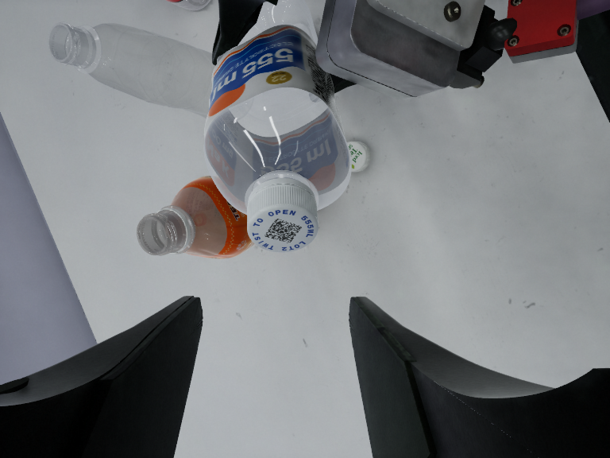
**Question:** What distance is pixel <0, 105> from the camera at?
**Answer:** 0.644 metres

**Question:** What's the z-distance of pixel <49, 235> from the camera?
**Answer:** 0.666 metres

**Question:** Give me the depth of pixel <267, 204>.
**Answer:** 0.157 metres

**Question:** camera to pixel <480, 130> distance pls
**Answer:** 0.359 metres

